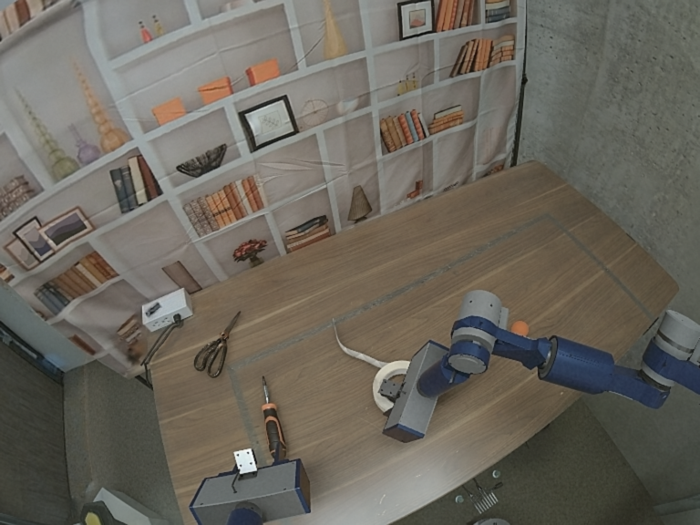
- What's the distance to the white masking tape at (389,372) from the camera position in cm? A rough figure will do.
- 69 cm
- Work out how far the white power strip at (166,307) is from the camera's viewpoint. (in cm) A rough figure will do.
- 85 cm
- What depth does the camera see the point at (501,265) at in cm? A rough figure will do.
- 91 cm
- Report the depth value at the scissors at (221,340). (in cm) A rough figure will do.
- 82 cm
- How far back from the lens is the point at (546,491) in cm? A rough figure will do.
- 116 cm
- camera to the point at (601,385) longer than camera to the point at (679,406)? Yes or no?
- no
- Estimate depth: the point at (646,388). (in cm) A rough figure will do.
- 33 cm
